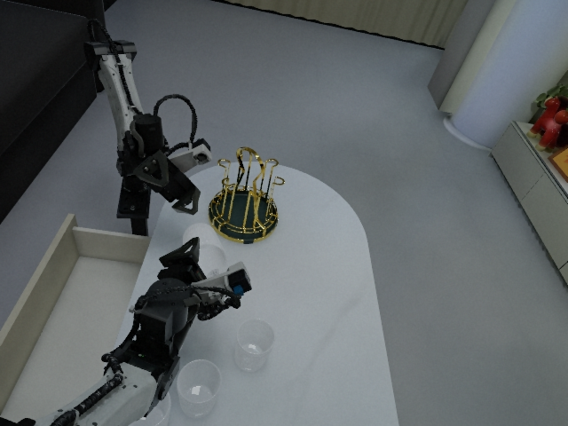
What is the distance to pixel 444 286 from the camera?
5.279 feet

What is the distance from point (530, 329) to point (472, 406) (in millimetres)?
470

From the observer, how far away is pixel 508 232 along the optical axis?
1934mm

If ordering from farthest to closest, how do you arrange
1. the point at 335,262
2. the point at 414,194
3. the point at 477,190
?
the point at 477,190 > the point at 414,194 > the point at 335,262

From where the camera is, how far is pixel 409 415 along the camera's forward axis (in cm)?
121.2

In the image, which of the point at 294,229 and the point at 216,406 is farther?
the point at 294,229

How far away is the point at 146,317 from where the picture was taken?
513 millimetres

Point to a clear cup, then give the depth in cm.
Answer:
(260,335), 84.2 cm

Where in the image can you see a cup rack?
(242, 218)

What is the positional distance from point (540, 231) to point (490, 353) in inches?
31.46

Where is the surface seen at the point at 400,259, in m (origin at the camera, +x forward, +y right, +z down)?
(1.668, 0.492, 0.196)

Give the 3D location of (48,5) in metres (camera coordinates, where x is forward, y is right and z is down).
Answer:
(1.781, -1.061, -0.933)

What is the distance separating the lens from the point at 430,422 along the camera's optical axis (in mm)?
1209

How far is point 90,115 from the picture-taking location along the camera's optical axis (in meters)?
1.958

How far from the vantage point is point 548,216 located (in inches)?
73.51

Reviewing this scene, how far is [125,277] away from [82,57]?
3.802 feet

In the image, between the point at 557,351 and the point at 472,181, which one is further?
the point at 472,181

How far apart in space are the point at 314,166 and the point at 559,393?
4.390 ft

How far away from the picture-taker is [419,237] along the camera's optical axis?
1.787 meters
